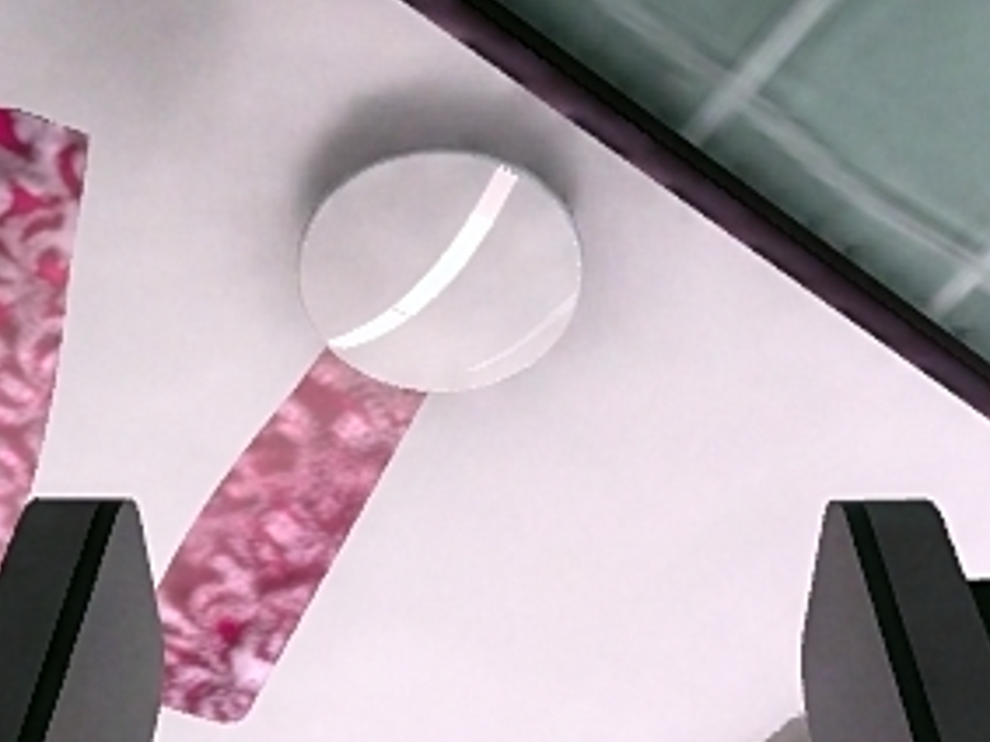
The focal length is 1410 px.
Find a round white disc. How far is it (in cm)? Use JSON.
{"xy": [418, 253], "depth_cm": 13.8}
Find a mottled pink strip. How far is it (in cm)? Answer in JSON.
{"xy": [22, 211], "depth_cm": 14.9}
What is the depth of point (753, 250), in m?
0.152
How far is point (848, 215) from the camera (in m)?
0.159
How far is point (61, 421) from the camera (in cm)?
16.6
